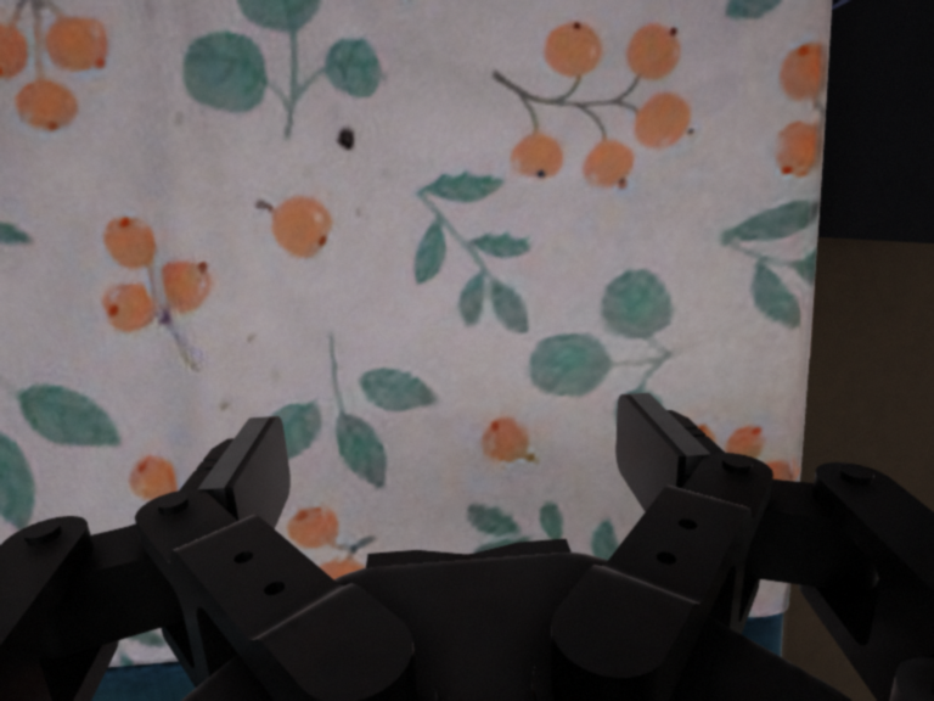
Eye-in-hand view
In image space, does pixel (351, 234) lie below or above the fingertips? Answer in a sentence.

Pixel (351, 234) appears above the fingertips in the photo.

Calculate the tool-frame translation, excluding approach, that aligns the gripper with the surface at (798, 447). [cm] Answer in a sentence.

You'd go 16.9cm right and 5.9cm down.

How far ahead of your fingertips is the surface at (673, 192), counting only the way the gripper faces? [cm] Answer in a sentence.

It's 10.5cm.

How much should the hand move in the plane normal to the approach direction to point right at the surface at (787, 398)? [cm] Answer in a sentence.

The gripper should go 16.0cm right and 3.5cm down.

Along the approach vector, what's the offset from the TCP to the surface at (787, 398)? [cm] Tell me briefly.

About 9.9cm, forward only.

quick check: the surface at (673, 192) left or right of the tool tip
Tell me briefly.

right

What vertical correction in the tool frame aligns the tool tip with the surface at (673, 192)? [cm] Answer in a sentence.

I'd say 5.8cm up.

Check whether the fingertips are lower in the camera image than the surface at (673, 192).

Yes.

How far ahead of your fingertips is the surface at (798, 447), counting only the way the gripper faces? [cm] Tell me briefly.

9.8cm ahead.

